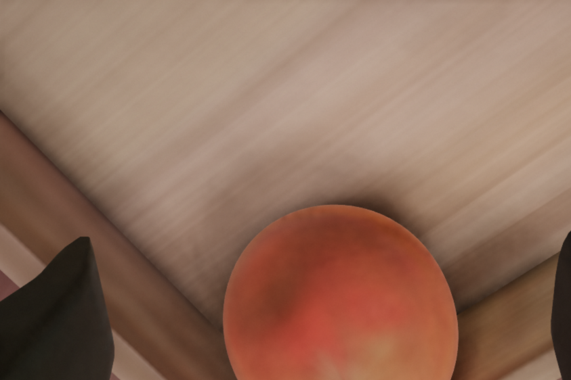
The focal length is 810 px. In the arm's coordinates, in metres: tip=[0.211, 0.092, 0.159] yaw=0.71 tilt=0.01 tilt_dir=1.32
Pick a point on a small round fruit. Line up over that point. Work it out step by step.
Small round fruit: at (326, 312)
Where the gripper would land: (337, 147)
Gap right in the picture ~ -0.002 m
Gap up in the picture ~ -0.021 m
Picture right, in the arm's axes = (cos(yaw), sin(yaw)) = (cos(0.71), sin(0.71)) = (0.758, 0.652)
Picture up, in the arm's axes = (-sin(yaw), cos(yaw)) = (-0.652, 0.758)
Move = gap right * picture right + gap up * picture up = -0.002 * (0.758, 0.652) + (-0.021) * (-0.652, 0.758) = (0.012, -0.017) m
Goal = tip + move = (0.211, 0.092) + (0.012, -0.017) = (0.223, 0.075) m
Distance to move = sqrt(0.012**2 + (-0.017)**2) = 0.021 m
Lined up before moving (within 0.02 m)? 0.021 >= 0.02, so no
